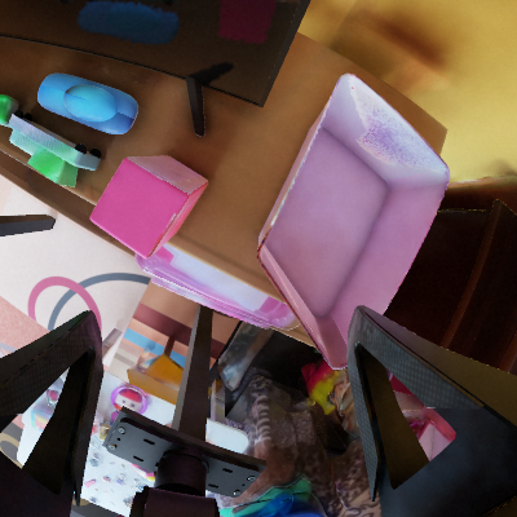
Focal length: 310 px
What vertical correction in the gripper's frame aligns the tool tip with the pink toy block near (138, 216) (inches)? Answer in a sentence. For the arm to point straight at the pink toy block near (138, 216), its up/down shift in the end effector's frame is 0.9 inches down.
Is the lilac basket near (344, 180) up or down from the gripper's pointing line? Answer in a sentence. For pointing at the lilac basket near (344, 180), the required vertical shift in the end effector's frame is down.
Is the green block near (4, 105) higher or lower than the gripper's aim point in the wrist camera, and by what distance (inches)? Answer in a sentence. In the end effector frame, the vertical misalignment between the approach axis and the green block near (4, 105) is 2.6 inches up.
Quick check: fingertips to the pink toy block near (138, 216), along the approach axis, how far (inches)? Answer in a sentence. Along the gripper's pointing direction, the pink toy block near (138, 216) lies ahead of the fingertips by 5.2 inches.
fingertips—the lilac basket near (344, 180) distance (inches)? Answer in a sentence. The lilac basket near (344, 180) is located 11.2 inches from the end effector's fingertips.
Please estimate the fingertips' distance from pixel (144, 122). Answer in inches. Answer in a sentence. The straight-line distance between the gripper tips and pixel (144, 122) is 11.4 inches.
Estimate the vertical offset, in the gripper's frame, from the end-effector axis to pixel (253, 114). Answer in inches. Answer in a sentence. The gripper's vertical error to pixel (253, 114), expressed in its own frame, is 1.4 inches up.
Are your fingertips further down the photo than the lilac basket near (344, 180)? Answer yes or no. Yes.
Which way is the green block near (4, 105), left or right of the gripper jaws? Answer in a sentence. In the photo, the green block near (4, 105) is found to the left of the gripper.
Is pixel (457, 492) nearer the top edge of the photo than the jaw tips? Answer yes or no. No.
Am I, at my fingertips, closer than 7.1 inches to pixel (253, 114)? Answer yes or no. No
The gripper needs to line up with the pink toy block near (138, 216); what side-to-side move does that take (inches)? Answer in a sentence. Centering the tool tip on the pink toy block near (138, 216) calls for a sideways translation of 2.3 inches to the left.
